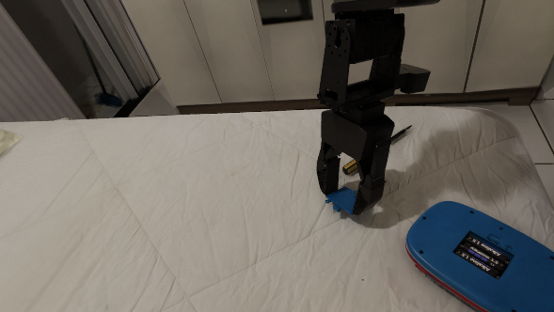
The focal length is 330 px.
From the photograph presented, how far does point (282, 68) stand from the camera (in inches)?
71.02

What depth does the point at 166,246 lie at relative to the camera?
21.05 inches

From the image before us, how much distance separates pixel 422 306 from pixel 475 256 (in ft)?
0.303

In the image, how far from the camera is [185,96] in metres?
2.085

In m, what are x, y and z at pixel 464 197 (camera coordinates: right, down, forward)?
(0.293, 0.068, 0.491)

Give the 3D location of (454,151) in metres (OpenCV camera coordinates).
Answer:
(0.317, -0.003, 0.569)

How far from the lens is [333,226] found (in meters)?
0.495

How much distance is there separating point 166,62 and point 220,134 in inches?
54.38

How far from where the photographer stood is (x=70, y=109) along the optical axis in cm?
190.7

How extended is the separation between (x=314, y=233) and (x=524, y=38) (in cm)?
151.5

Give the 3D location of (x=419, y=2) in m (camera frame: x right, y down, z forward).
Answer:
(0.131, -0.137, 0.311)

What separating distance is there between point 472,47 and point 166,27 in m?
1.488

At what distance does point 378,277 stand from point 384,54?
0.278 meters

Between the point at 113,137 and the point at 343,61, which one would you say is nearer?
the point at 343,61

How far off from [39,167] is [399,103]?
154.6 cm

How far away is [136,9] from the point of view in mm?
1789

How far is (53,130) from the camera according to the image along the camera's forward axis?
0.941 meters

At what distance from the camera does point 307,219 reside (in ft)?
1.698

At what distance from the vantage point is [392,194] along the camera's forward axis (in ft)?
1.711
